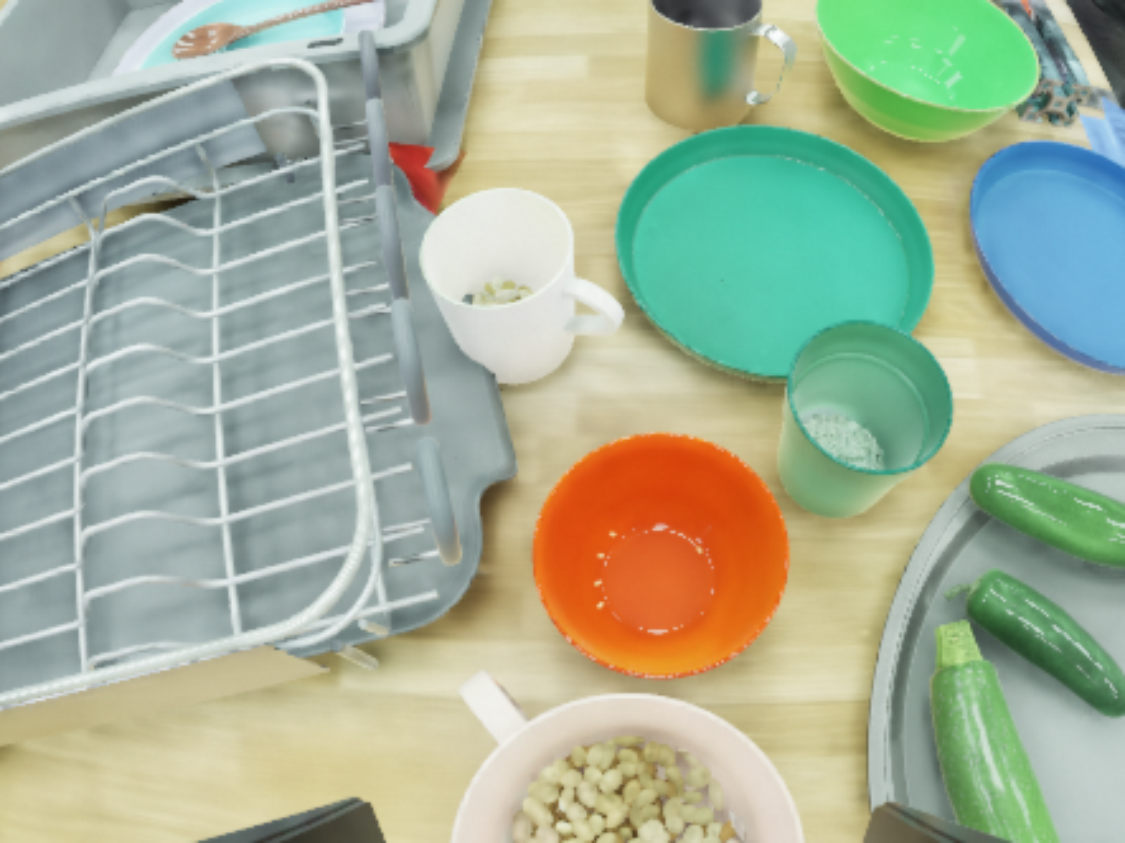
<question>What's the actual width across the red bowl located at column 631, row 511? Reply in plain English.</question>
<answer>I'd say 11.1 cm.</answer>
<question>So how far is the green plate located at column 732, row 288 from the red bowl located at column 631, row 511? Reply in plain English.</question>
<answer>roughly 14.8 cm</answer>
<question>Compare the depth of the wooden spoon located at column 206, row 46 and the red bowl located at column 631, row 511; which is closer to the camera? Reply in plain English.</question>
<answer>The nearer one is the red bowl.</answer>
